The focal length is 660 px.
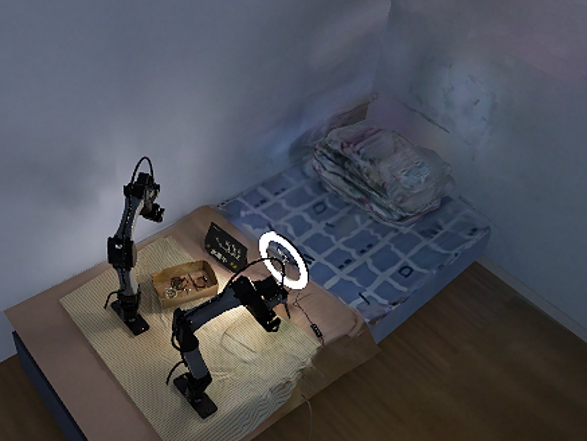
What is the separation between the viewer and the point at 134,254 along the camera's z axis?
2.38 meters

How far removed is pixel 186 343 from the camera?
2115mm

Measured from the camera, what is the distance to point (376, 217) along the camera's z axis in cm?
331.2

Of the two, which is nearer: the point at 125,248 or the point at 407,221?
the point at 125,248

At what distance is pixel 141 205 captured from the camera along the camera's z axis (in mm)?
2428

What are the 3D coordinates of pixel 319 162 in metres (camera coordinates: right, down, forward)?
(0.133, -0.304, 3.426)

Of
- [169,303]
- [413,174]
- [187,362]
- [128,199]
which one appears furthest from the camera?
[413,174]

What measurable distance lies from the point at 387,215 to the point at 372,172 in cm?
22.4

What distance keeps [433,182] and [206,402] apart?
5.036 feet

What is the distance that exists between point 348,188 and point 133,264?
1.32 meters

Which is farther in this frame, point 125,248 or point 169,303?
point 169,303

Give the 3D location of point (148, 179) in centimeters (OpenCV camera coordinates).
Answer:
(-56.0, -15.8, 253.5)

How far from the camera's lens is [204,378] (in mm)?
2319

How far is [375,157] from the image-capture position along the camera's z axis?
321.4 cm

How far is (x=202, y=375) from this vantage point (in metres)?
2.30

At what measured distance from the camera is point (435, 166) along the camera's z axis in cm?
322.7

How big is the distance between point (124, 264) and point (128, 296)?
0.853 ft
